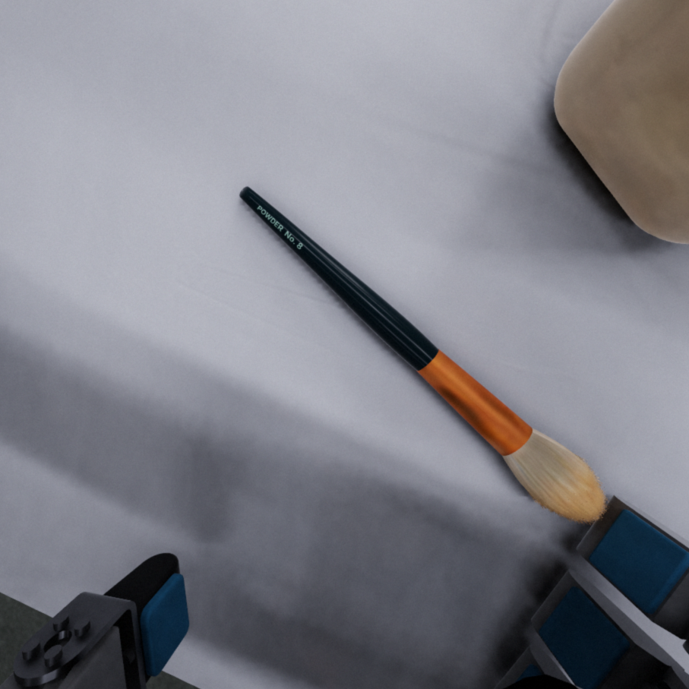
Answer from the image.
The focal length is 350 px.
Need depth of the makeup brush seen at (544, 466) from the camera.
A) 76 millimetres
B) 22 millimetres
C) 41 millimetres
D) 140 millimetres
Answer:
D) 140 millimetres
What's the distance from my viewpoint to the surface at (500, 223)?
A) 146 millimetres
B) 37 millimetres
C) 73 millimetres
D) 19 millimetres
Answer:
A) 146 millimetres
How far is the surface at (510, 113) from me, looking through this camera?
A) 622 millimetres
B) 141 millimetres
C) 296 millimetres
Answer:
B) 141 millimetres
